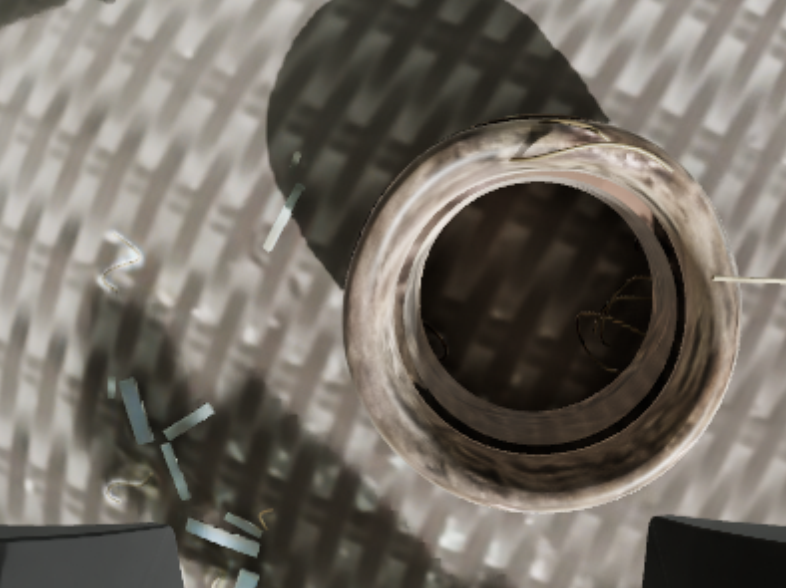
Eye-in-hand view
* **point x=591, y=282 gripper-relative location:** Right by 0.046 metres, up by 0.025 metres, forward by 0.136 metres
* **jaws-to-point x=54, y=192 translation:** Left by 0.144 metres, up by 0.056 metres, forward by 0.124 metres
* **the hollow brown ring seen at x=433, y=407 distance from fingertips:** 0.093 metres
